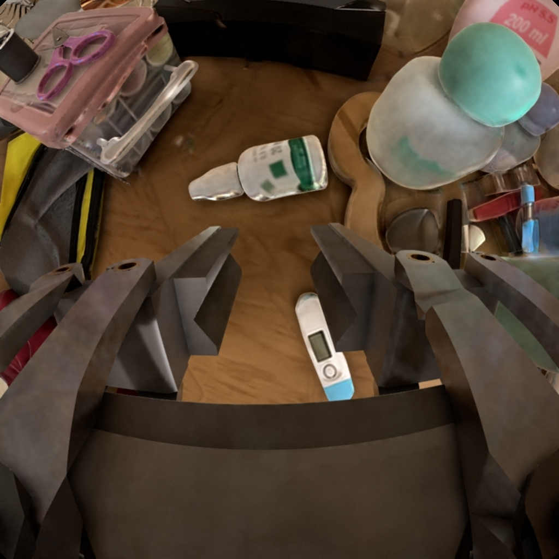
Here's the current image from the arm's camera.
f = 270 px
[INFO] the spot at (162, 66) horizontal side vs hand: Left
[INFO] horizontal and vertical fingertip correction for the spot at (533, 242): 178mm right, 7mm up
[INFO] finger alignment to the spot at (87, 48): 102mm left, 116mm up
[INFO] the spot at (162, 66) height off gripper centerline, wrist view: 104mm up
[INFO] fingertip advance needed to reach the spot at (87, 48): 15mm
